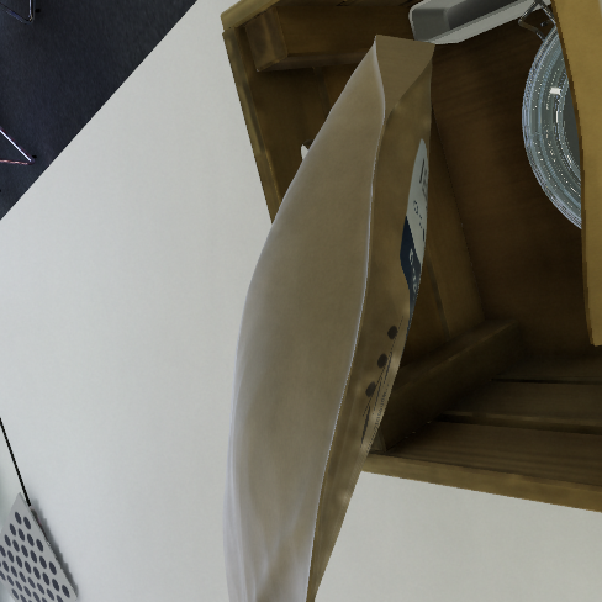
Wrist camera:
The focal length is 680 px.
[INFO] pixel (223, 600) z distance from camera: 0.75 m.
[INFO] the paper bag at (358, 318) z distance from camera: 0.14 m.
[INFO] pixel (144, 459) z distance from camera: 0.79 m.
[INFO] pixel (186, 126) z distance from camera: 0.56 m.
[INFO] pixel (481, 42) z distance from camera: 0.35 m.
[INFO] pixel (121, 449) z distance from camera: 0.83 m.
